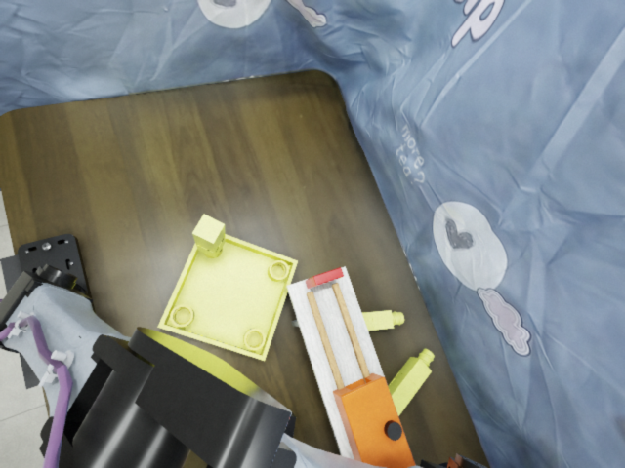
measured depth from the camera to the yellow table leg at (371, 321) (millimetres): 561
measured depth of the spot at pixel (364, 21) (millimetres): 501
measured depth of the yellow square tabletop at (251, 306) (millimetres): 541
